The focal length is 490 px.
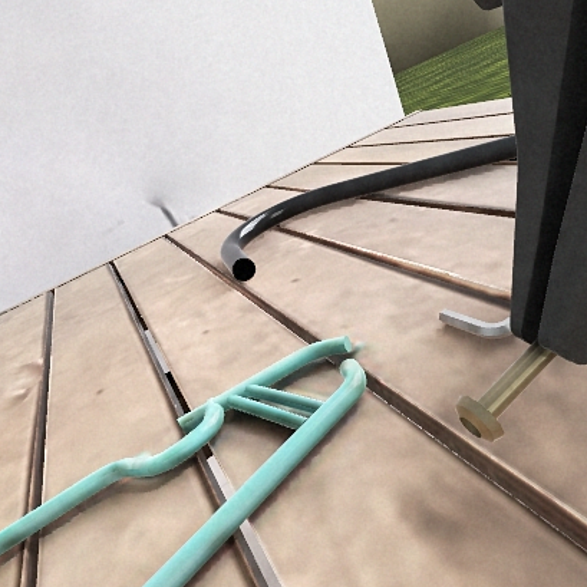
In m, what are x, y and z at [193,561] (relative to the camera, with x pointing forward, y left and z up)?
(0.101, 0.020, -0.055)

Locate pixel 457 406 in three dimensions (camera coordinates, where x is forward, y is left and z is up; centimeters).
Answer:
(8.8, -3.1, -2.1)

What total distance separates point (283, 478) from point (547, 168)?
8.7 cm

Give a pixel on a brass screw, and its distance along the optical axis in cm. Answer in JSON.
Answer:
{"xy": [472, 414], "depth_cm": 8.3}

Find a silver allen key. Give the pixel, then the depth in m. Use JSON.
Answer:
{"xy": [494, 327], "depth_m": 0.129}

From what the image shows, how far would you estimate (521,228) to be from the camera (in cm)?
8.9

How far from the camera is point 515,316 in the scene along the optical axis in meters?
0.090

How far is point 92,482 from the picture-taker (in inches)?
5.54

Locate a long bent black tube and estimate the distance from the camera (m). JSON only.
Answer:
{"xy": [355, 190], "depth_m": 0.309}

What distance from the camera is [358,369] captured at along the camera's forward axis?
13.5cm

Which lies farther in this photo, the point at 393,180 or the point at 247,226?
the point at 247,226

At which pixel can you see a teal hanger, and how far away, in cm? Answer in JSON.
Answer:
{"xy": [171, 580], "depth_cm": 9.9}

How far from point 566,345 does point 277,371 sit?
8.9 cm

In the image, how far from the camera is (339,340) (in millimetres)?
152

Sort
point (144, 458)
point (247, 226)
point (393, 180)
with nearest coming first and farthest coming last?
point (144, 458) < point (393, 180) < point (247, 226)

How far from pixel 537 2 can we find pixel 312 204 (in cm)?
24.3

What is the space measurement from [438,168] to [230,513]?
0.231 metres

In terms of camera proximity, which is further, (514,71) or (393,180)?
(393,180)

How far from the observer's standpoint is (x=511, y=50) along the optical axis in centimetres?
9.1

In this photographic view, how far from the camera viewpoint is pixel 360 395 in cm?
13.0

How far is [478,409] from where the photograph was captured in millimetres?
83
